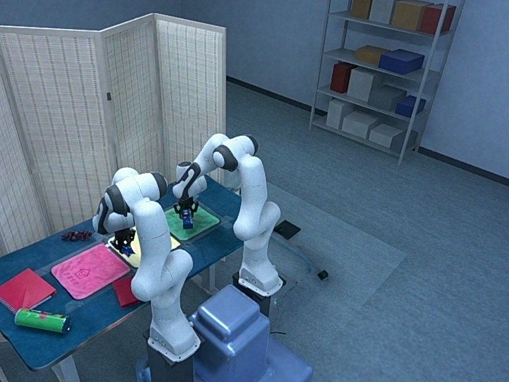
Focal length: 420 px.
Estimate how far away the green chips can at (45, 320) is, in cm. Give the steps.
Physical span: about 21.5 cm
Endpoints: (16, 315), (70, 325)
Apparent span = sqrt((70 - 16)^2 + (325 - 315)^2) = 55 px
Distance from the camera = focal length * physical span / apparent span = 420 * 21.5 / 55 = 164.2 cm
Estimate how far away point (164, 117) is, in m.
2.775
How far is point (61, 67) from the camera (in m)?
2.117
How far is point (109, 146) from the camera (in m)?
2.366
